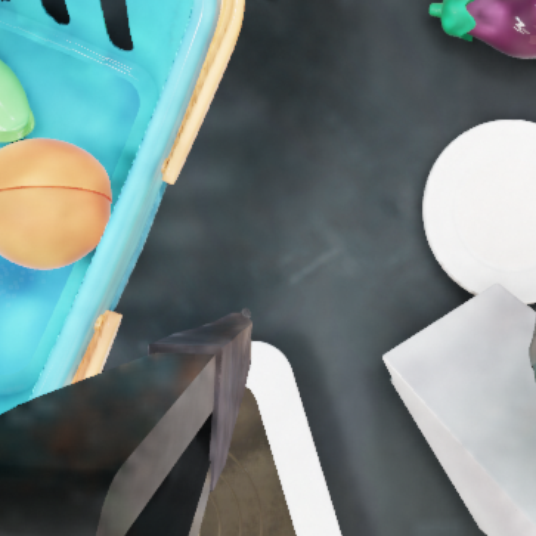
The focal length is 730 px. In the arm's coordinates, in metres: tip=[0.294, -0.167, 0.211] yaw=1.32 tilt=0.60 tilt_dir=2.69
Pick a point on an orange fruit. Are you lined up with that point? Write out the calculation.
Orange fruit: pixel (56, 235)
Where the gripper would land if lowered straight down: (299, 311)
Offset right in the picture ≈ -0.110 m
Offset up in the picture ≈ 0.034 m
Picture right, in the arm's axes = (cos(yaw), sin(yaw)) = (cos(1.32), sin(1.32)) = (0.248, 0.969)
Picture up, in the arm's axes = (-sin(yaw), cos(yaw)) = (-0.969, 0.248)
Move = offset right × picture right + offset up × picture up = -0.110 × (0.248, 0.969) + 0.034 × (-0.969, 0.248) = (-0.060, -0.098) m
New position = tip + move = (0.294, -0.167) + (-0.060, -0.098) = (0.234, -0.265) m
Distance to move = √((-0.060)² + (-0.098)²) = 0.115 m
Lined up (within 0.02 m)? 0.115 ≥ 0.02, so no
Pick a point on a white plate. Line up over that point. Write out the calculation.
White plate: pixel (490, 225)
Where the gripper would land if lowered straight down: (299, 311)
Offset right in the picture ≈ 0.104 m
Offset up in the picture ≈ 0.047 m
Picture right, in the arm's axes = (cos(yaw), sin(yaw)) = (cos(1.32), sin(1.32)) = (0.248, 0.969)
Picture up, in the arm's axes = (-sin(yaw), cos(yaw)) = (-0.969, 0.248)
Move = offset right × picture right + offset up × picture up = 0.104 × (0.248, 0.969) + 0.047 × (-0.969, 0.248) = (-0.020, 0.112) m
New position = tip + move = (0.294, -0.167) + (-0.020, 0.112) = (0.274, -0.055) m
Distance to move = √((-0.020)² + 0.112²) = 0.114 m
Lined up before the move (within 0.02 m)? 0.114 ≥ 0.02, so no
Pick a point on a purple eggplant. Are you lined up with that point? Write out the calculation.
Purple eggplant: pixel (526, 24)
Where the gripper would land if lowered straight down: (299, 311)
Offset right in the picture ≈ 0.111 m
Offset up in the picture ≈ 0.146 m
Picture right, in the arm's axes = (cos(yaw), sin(yaw)) = (cos(1.32), sin(1.32)) = (0.248, 0.969)
Picture up, in the arm's axes = (-sin(yaw), cos(yaw)) = (-0.969, 0.248)
Move = offset right × picture right + offset up × picture up = 0.111 × (0.248, 0.969) + 0.146 × (-0.969, 0.248) = (-0.114, 0.144) m
New position = tip + move = (0.294, -0.167) + (-0.114, 0.144) = (0.180, -0.023) m
Distance to move = √((-0.114)² + 0.144²) = 0.184 m
Lined up (within 0.02 m)? 0.184 ≥ 0.02, so no
